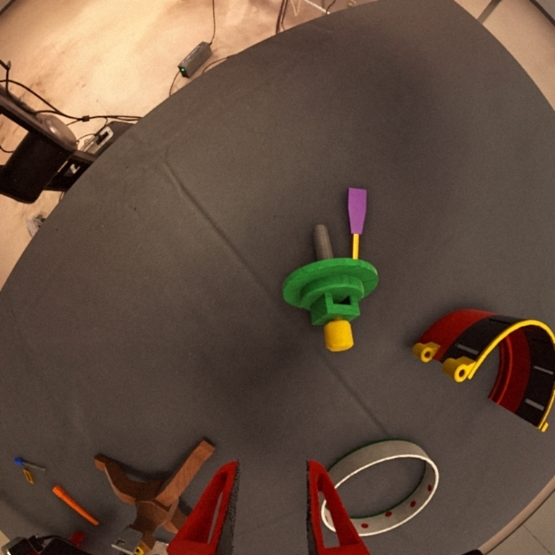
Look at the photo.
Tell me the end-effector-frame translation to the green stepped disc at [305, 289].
2.1 centimetres right, then 8.5 centimetres up, then 7.0 centimetres forward
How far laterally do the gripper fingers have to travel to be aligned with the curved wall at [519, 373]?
25.9 centimetres right
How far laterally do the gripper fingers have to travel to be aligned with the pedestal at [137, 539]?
11.3 centimetres left
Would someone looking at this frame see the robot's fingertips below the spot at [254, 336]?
yes
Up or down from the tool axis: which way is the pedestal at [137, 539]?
down
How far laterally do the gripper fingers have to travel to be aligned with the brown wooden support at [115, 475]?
17.3 centimetres left
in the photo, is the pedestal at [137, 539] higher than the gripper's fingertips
no
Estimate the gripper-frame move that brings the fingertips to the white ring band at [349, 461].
7.1 centimetres right, then 8.2 centimetres down, then 10.6 centimetres forward
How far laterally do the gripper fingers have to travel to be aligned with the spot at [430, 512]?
21.1 centimetres right
